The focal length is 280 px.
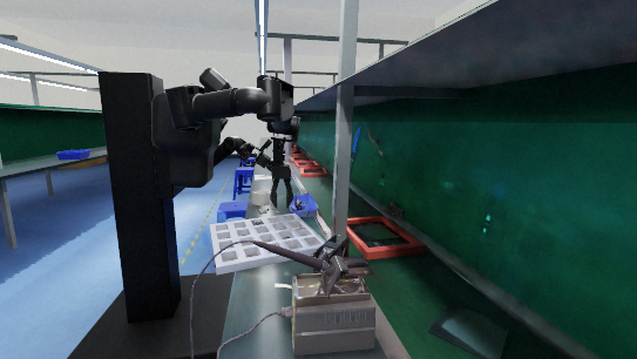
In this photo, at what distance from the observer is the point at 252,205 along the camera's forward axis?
54.89 inches

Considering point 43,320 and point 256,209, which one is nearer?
point 256,209

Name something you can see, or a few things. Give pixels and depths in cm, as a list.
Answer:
- soldering station (357, 319): 51.7 cm
- dark thin sheet (469, 338): 57.2 cm
- grey metal post (341, 195): 87.4 cm
- soldering iron stand (353, 289): 56.4 cm

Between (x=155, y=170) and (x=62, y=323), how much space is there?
133.1 centimetres

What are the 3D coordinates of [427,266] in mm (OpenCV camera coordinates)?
(325, 260, 847)

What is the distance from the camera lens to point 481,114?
82.7 centimetres

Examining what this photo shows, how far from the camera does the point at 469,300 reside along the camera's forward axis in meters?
0.692

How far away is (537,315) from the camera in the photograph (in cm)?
62.4

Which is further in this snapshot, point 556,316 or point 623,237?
point 556,316

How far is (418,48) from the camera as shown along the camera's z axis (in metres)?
0.406

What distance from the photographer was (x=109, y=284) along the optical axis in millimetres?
1985

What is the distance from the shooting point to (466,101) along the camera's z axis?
0.892 metres

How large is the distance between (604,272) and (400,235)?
563 millimetres

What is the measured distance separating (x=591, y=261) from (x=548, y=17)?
49.3 cm

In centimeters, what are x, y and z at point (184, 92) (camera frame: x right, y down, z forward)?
(-41.4, -27.1, 83.3)

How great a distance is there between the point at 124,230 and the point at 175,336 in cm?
46.4

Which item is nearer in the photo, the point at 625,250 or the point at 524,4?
the point at 524,4

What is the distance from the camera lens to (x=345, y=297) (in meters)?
0.523
